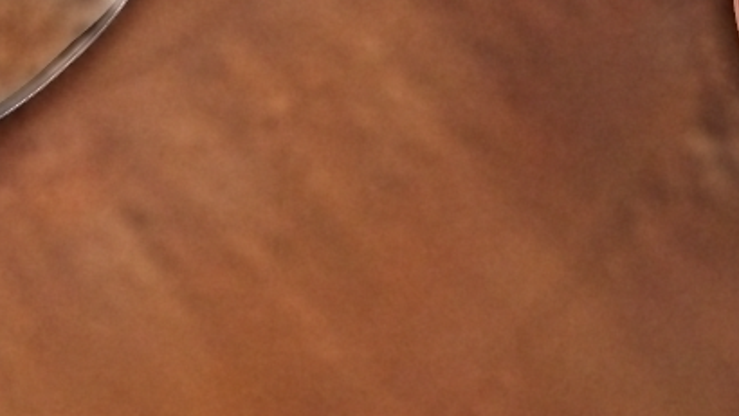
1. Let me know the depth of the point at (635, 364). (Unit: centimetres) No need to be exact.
About 17 cm.
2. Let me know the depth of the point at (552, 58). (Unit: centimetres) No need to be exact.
The point at (552, 58) sits about 17 cm away.
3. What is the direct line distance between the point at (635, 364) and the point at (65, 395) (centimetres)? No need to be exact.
8 cm or so.
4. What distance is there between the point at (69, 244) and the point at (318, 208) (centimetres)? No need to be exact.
That's roughly 3 cm.
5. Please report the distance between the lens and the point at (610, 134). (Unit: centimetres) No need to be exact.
Roughly 17 cm from the viewpoint.
